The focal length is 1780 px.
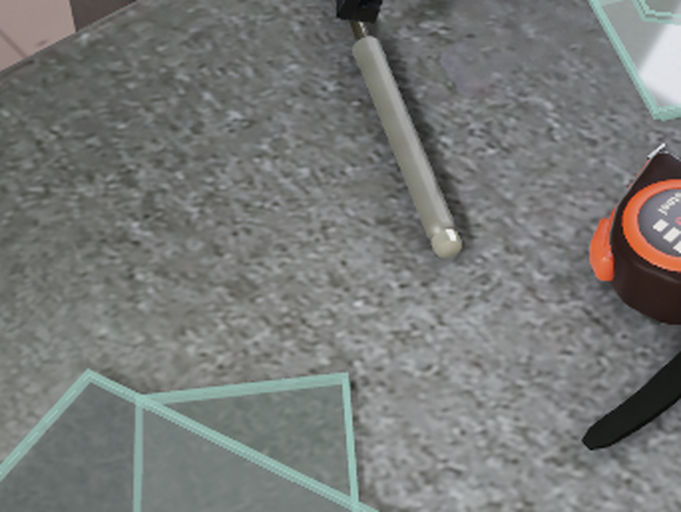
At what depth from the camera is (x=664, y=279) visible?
0.711 m

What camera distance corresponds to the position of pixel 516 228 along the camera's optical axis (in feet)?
2.555

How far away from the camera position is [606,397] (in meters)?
0.718

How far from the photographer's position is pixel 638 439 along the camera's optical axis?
704 mm

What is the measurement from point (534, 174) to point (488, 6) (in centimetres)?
11.5

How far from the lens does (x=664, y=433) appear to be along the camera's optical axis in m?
0.705

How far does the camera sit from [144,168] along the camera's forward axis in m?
0.814

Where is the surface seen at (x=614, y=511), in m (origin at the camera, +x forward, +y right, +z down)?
(0.683, 0.105, 0.097)

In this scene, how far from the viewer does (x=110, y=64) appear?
2.824ft

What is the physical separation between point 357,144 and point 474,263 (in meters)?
0.090

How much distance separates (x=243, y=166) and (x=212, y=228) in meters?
0.039

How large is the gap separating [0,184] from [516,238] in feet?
0.775

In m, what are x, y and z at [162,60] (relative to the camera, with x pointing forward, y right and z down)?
(0.861, -0.087, -0.095)

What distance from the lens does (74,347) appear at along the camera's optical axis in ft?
2.457
